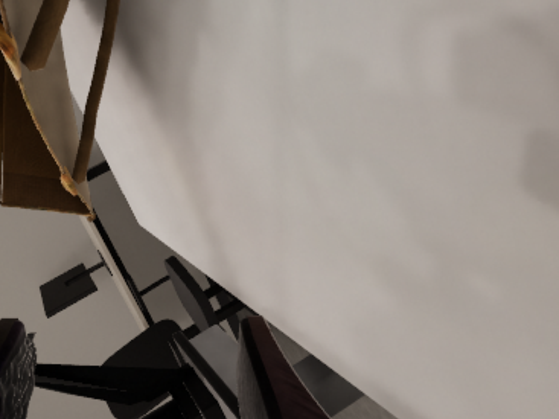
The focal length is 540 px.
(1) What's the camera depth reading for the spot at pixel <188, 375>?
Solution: 56.7 cm
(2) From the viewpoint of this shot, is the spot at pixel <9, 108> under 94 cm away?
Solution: Yes
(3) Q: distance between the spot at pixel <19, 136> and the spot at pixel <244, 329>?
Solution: 35.9 cm
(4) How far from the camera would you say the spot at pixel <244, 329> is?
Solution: 13.6 cm
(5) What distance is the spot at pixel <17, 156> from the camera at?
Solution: 41.2 cm
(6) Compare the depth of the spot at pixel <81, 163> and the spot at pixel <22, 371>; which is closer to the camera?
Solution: The spot at pixel <22, 371>
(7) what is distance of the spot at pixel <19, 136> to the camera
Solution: 41.5 cm
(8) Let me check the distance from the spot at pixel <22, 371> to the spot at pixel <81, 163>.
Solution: 26.5 cm
